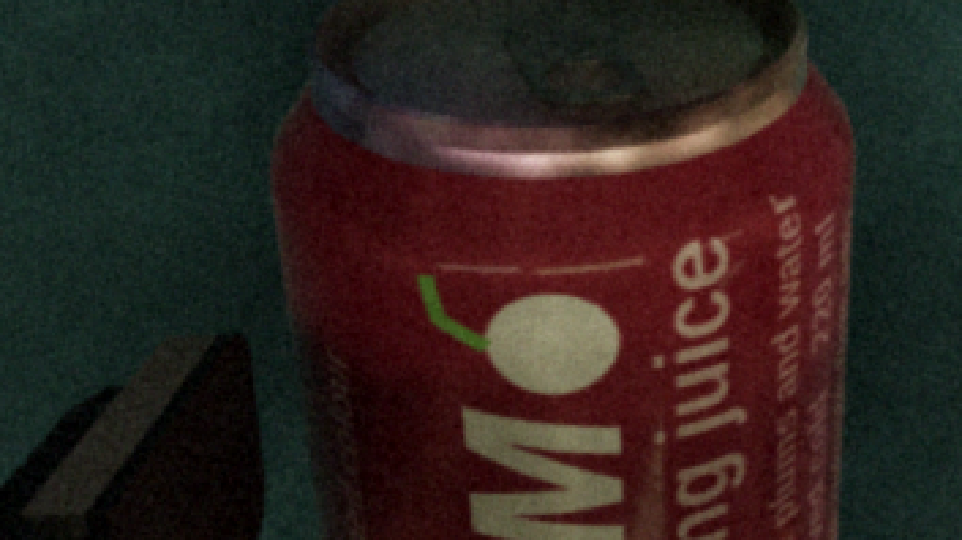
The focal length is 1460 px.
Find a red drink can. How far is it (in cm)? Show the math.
Location: (549, 437)
Opposite edges: (292, 332), (847, 332)
Size in the image = 847 - 292 = 555 px
Real size ~ 5.5 cm
Distance from the camera = focal length * real size / size in the image = 1460 * 5.5 / 555 = 14.5 cm
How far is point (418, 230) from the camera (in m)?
0.130
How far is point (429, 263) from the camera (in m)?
0.129
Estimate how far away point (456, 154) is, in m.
0.130
